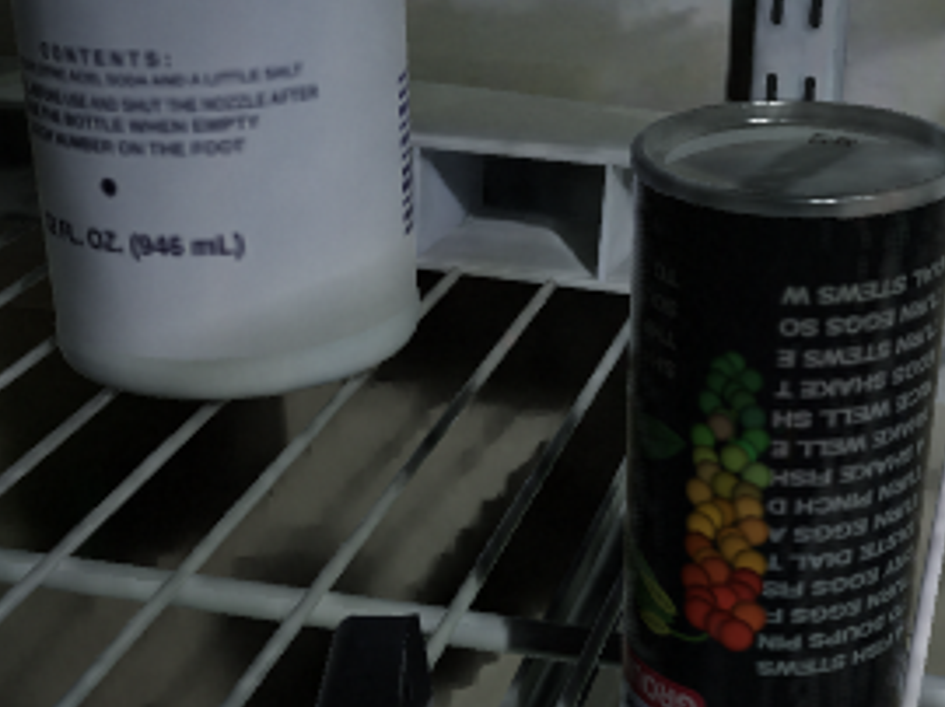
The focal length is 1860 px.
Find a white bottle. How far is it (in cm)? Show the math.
Pixel: (166, 71)
Edge pixels: (31, 147), (409, 130)
Size in the image = √((409 − 31)² + (147 − 130)²) = 378 px
True size ≈ 7.7 cm
Distance from the camera = focal length × true size / size in the image = 1860 × 7.7 / 378 = 37.9 cm
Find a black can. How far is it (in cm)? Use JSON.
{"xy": [750, 204], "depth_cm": 20.9}
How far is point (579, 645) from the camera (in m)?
0.308
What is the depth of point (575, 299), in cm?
57.5
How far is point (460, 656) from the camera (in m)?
0.649
